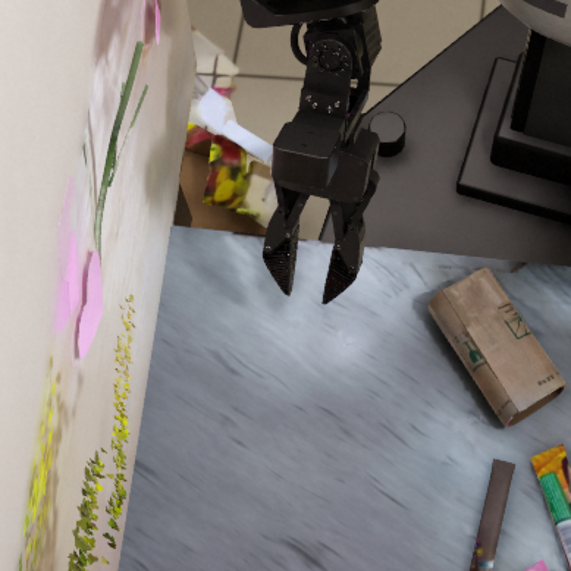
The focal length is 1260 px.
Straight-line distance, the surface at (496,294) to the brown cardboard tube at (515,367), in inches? The actual distance between the surface at (496,294) and the brown cardboard tube at (515,367) is close to 3.0 inches.
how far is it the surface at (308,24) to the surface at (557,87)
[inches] The surface at (308,24) and the surface at (557,87) are 24.0 inches apart.
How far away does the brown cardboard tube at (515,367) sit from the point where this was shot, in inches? The distance from the camera to the brown cardboard tube at (515,367) comes out to 46.6 inches.
